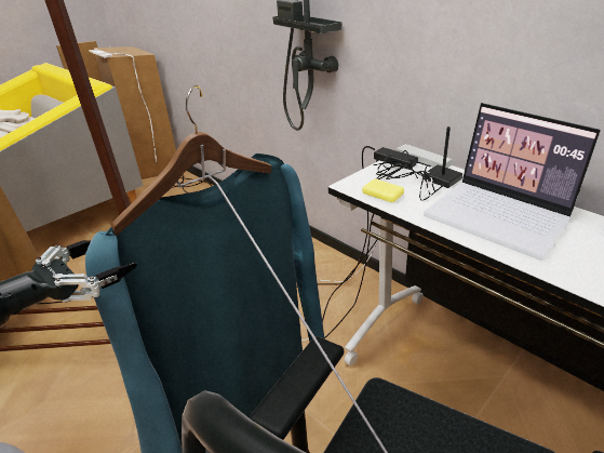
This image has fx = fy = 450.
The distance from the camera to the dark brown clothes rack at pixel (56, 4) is one hundred thirty-seven centimetres.
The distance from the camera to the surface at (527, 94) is one hundred thirty-four centimetres.
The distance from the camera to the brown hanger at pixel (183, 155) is eighty centimetres.
